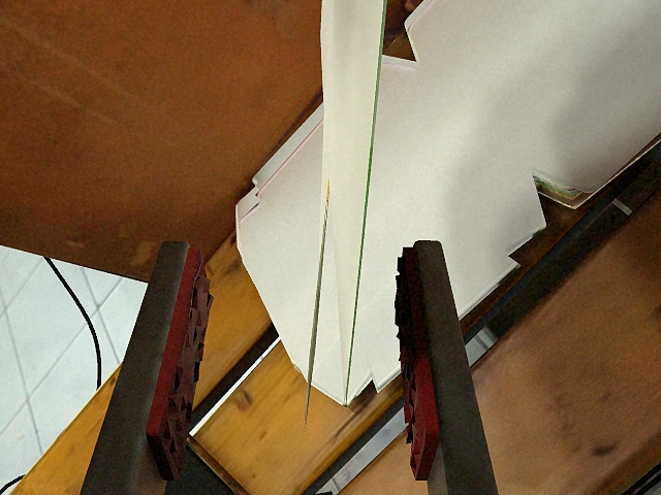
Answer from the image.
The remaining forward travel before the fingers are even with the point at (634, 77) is 0.19m.
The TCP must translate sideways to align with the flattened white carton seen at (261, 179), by 0.05m left.
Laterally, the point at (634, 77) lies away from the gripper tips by 0.16m right.
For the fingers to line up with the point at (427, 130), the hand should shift 0.07m right.
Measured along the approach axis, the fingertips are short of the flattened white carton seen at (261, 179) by 0.27m.
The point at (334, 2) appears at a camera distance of 0.09m.
